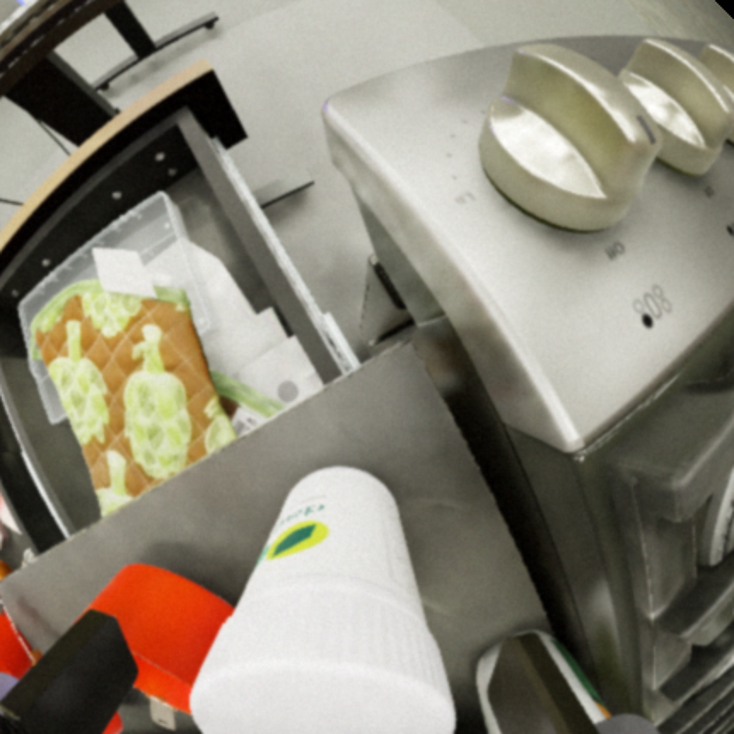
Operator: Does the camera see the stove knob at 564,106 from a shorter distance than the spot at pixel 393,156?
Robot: yes
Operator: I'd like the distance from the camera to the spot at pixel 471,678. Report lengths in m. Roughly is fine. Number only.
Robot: 0.16
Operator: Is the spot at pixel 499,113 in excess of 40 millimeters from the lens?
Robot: yes
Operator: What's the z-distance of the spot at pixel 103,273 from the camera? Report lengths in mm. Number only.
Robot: 192
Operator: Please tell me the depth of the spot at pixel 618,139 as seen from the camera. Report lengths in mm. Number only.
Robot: 55
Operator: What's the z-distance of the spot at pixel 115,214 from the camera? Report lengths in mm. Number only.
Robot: 253
